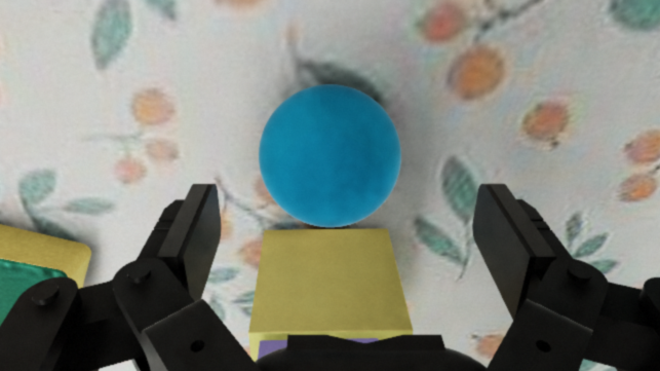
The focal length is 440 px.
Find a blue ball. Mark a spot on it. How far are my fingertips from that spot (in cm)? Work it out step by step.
Where the fingertips would meet: pixel (346, 197), depth ≈ 15.3 cm
Blue ball: pixel (314, 147), depth ≈ 16.8 cm
Forward = object depth − fingertip depth = 16.8 − 15.3 = 1.5 cm
Right of the fingertips ≈ -1.1 cm
Down from the fingertips ≈ -1.6 cm
Straight-line distance = √(forward² + right² + down²) = √(1.5² + (-1.1)² + (-1.6)²) = 2.5 cm
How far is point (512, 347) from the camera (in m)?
0.08
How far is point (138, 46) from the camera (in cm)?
20.7
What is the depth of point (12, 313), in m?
0.09
